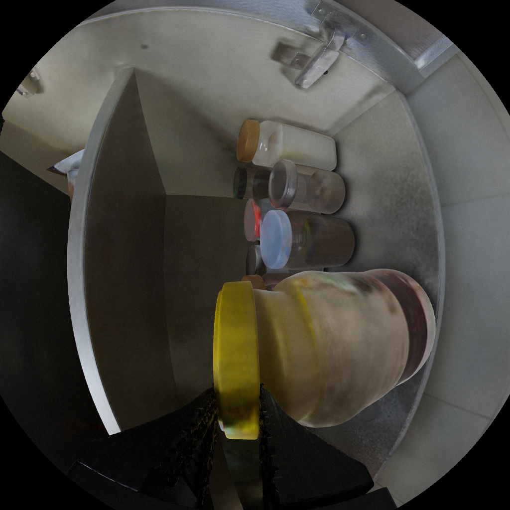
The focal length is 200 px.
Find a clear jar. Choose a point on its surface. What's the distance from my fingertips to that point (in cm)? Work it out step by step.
Where the fingertips would meet: at (239, 394), depth ~ 9.0 cm
Clear jar: at (329, 246), depth ~ 22.3 cm
Ahead = object depth - fingertip depth = 22.3 - 9.0 = 13.3 cm
Right of the fingertips ~ 9.6 cm
Down from the fingertips ~ -8.6 cm
Total distance = sqrt(ahead**2 + right**2 + down**2) = sqrt(13.3**2 + 9.6**2 + (-8.6)**2) = 18.5 cm
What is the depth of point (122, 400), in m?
0.130
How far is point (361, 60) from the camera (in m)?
0.111
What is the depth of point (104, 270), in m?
0.147
